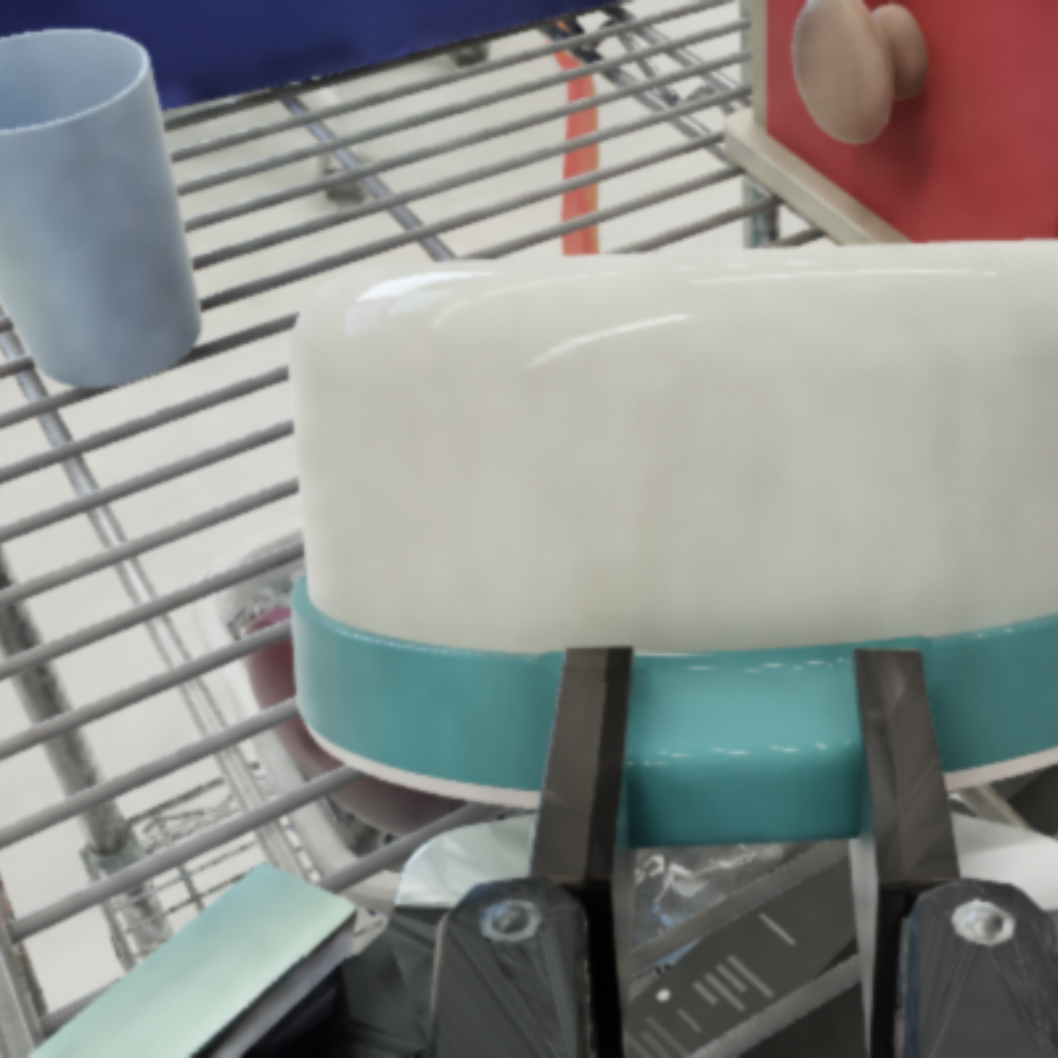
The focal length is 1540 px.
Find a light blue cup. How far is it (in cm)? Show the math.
Pixel: (96, 231)
Opposite edges: (2, 38), (167, 367)
Apparent size = √((167 - 2)² + (367 - 38)²) = 368 px
True size ≈ 7.8 cm
Distance = focal length × true size / apparent size = 1540 × 7.8 / 368 = 32.6 cm
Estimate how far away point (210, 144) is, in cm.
44.1
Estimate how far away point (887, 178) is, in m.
0.371
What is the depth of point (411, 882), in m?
0.133
